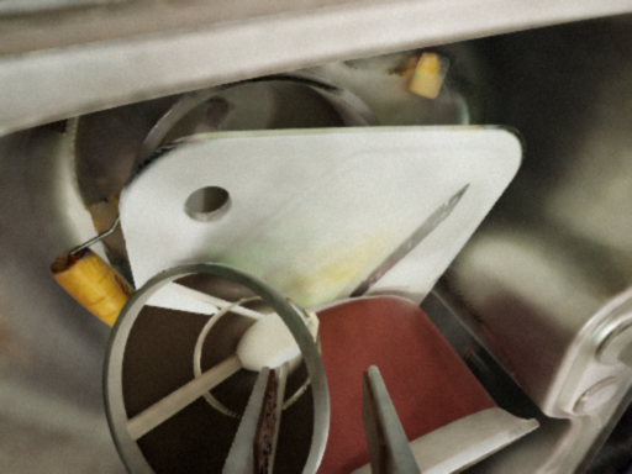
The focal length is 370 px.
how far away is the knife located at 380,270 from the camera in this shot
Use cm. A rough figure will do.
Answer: 28 cm
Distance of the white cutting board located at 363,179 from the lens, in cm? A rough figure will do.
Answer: 20 cm
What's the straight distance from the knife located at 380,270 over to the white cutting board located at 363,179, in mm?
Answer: 102 mm
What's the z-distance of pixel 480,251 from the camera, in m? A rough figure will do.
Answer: 0.31 m
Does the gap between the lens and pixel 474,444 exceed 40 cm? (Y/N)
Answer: N
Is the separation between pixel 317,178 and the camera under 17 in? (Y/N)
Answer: Y
